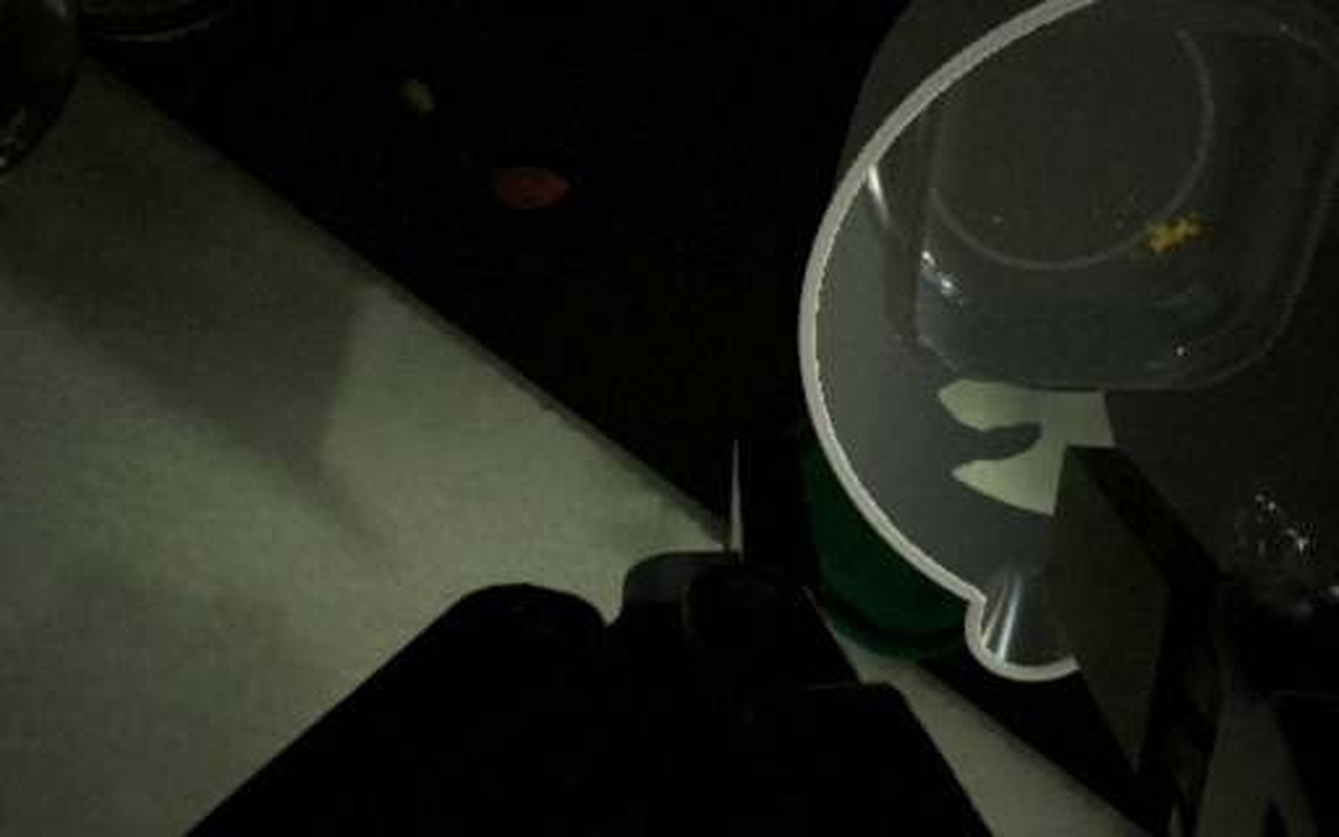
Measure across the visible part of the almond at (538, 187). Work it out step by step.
Actual size ≈ 1.8 cm
Opposite edges: (494, 187), (567, 187)
Size in pixels = 567 − 494 = 73 px
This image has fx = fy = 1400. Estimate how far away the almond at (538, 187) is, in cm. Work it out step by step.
Depth = focal length × actual size ÷ size in pixels = 1400 × 1.8 ÷ 73 = 34.5 cm
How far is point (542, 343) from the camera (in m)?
0.377
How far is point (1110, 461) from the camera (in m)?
0.160
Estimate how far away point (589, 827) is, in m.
0.120
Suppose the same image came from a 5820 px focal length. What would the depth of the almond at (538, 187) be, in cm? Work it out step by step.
Depth = focal length × actual size ÷ size in pixels = 5820 × 1.8 ÷ 73 = 143.5 cm
